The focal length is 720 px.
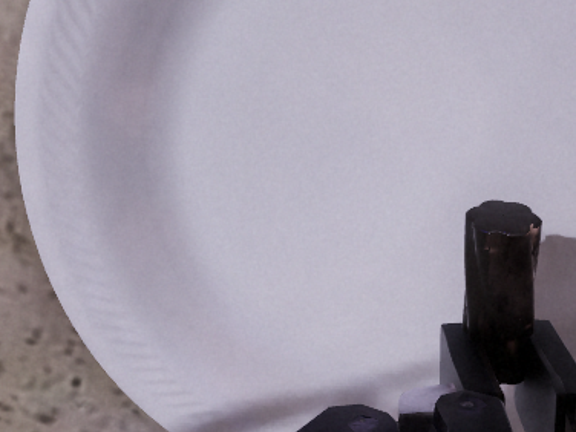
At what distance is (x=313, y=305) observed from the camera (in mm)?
216

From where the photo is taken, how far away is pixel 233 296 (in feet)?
0.709

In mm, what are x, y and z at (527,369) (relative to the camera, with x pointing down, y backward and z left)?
(33, -152, -51)

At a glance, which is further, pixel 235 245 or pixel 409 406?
pixel 235 245

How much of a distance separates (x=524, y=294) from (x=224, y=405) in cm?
10.4

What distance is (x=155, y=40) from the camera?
0.186 metres

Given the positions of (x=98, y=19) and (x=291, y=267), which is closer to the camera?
(x=98, y=19)

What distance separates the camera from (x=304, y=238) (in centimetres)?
20.9

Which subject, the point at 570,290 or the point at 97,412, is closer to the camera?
the point at 570,290

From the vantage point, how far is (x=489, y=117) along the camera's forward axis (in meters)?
0.192

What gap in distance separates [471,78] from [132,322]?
4.50 inches

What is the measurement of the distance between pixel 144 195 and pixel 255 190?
0.099ft

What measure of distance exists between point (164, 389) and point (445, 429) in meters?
0.109

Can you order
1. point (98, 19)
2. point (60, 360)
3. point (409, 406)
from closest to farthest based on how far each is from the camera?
point (409, 406) < point (98, 19) < point (60, 360)

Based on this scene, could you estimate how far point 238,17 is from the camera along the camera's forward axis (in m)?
0.188

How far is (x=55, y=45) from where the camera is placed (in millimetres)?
176

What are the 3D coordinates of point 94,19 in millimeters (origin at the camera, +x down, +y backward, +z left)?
(-47, -175, 46)

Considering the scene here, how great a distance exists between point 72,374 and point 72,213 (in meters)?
0.066

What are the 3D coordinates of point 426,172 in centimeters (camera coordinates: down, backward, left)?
(-1.2, -19.9, -3.9)

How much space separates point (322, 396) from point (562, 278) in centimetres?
8.1

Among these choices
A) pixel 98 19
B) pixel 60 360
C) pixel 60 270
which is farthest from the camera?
pixel 60 360

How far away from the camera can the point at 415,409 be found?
13.2 cm

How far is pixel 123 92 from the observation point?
0.187 m
